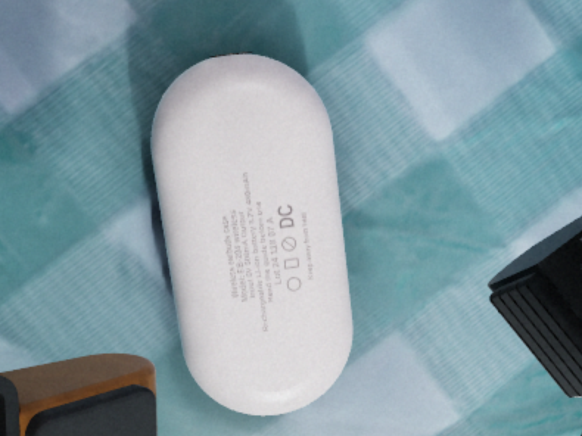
In three-dimensional space, how far apart are the spot at (504,289) and the spot at (370,159)? Reply in plain English.
Estimated: 7.5 centimeters.
In three-dimensional space, how far apart are the spot at (308,380) and the spot at (497,148)? Reply in plain English.
Estimated: 7.2 centimeters.
In three-dimensional space, how far apart are the spot at (257,226) and the spot at (404,158)? Reply in plain English.
Estimated: 4.6 centimeters.
Is the spot at (370,159) out past 48 centimeters from the camera?
no
If you measured from the camera, would the spot at (497,255) or the spot at (308,380) be closer? Reply in plain English.
Going with the spot at (308,380).
How far is the spot at (257,226) from me, looking through this camera? Reply in plain English.
It's about 17.3 centimeters away.
Is the spot at (504,289) further back in the scene than the spot at (497,148)?
no
